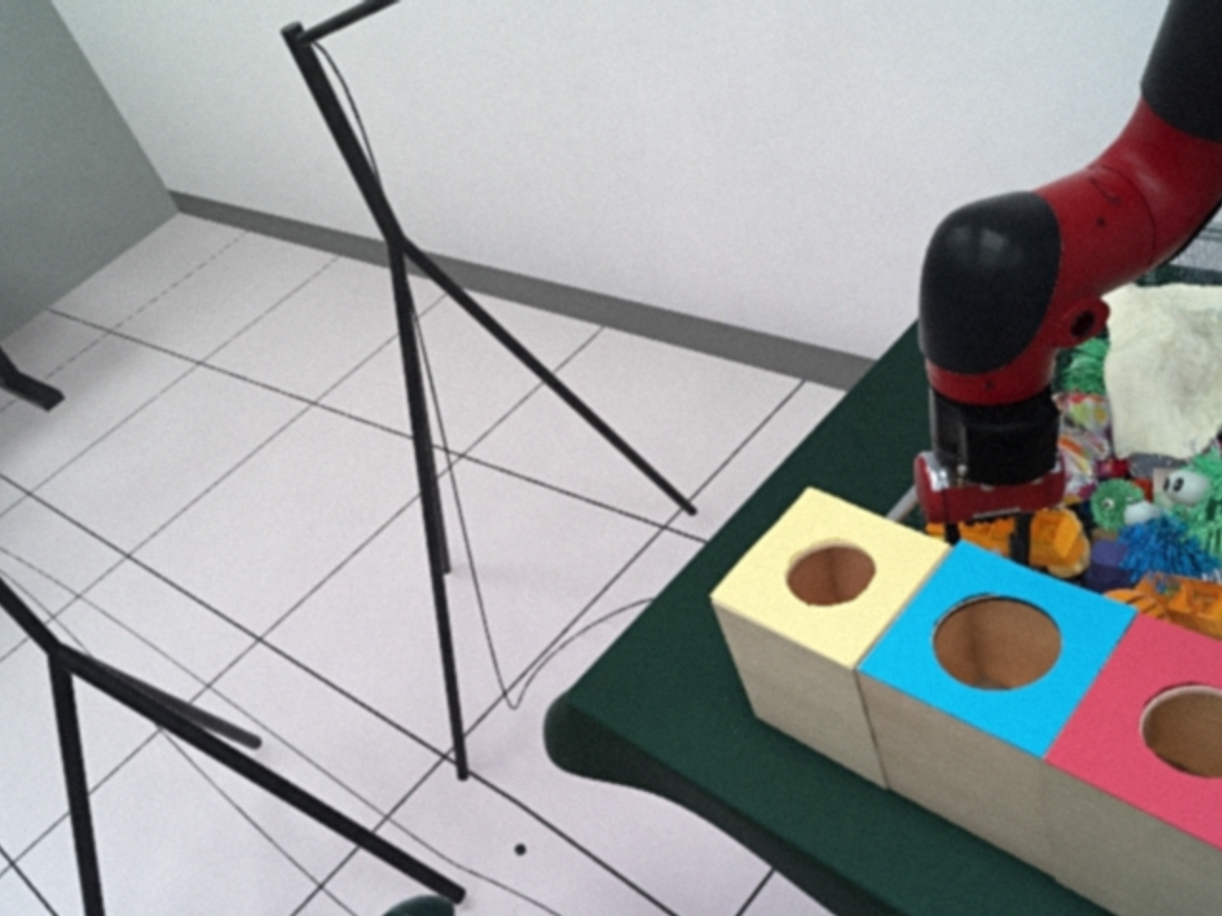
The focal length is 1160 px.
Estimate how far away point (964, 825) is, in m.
0.829
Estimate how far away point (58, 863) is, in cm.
215.3
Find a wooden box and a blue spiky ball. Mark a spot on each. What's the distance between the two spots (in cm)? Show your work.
Wooden box: at (840, 557), depth ≈ 94.5 cm
Blue spiky ball: at (1154, 545), depth ≈ 86.7 cm
Offset in the image plane ≈ 21.6 cm
Depth offset = 94.5 - 86.7 = 7.8 cm
Total distance = sqrt(offset in the image plane^2 + depth offset^2) = sqrt(21.6^2 + 7.8^2) = 23.0 cm
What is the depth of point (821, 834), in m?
0.868
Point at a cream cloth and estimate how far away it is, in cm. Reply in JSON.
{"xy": [1177, 356], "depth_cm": 98.1}
